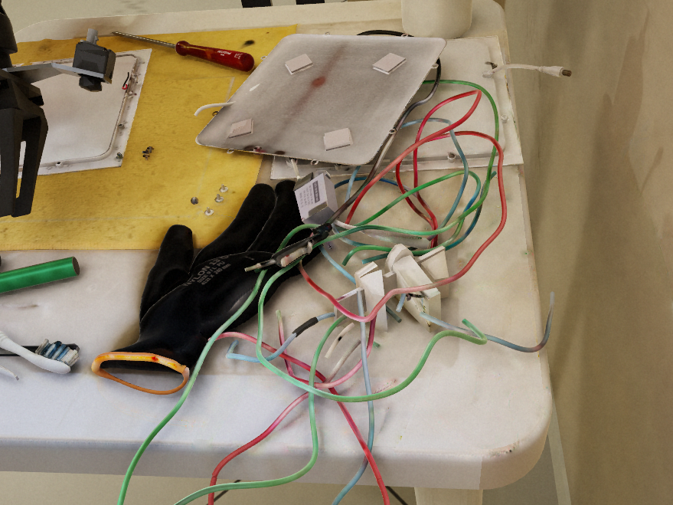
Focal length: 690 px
the black work glove seen at (185, 308) depth value: 0.50 m
nearest to cam (the panel cover seen at (300, 104)|the red white toothbrush seen at (44, 359)): The red white toothbrush
camera range to the point at (607, 92): 0.81 m
lens-to-point at (149, 480) distance: 1.22 m
